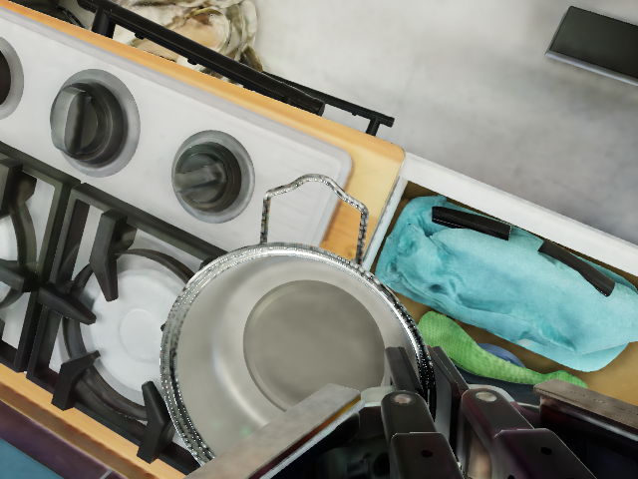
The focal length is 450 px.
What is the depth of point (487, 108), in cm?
73.7
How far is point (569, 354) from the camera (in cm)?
29.9
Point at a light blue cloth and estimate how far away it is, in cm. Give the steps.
Location: (461, 246)
Edges: (493, 334), (535, 235)
Size in pixels = sqrt((535 - 493)^2 + (334 - 235)^2) = 108 px
True size: about 7.0 cm
Depth = focal length * true size / size in pixels = 450 * 7.0 / 108 = 29.2 cm
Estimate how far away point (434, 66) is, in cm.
74.9
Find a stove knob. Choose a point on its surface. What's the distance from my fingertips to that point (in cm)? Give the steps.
Where the fingertips would meet: pixel (412, 370), depth: about 16.4 cm
Stove knob: pixel (98, 135), depth: about 24.6 cm
Ahead = object depth - fingertip depth = 24.6 - 16.4 = 8.2 cm
Right of the fingertips: about -15.5 cm
Down from the fingertips: about -10.5 cm
Total distance = sqrt(ahead^2 + right^2 + down^2) = sqrt(8.2^2 + (-15.5)^2 + (-10.5)^2) = 20.4 cm
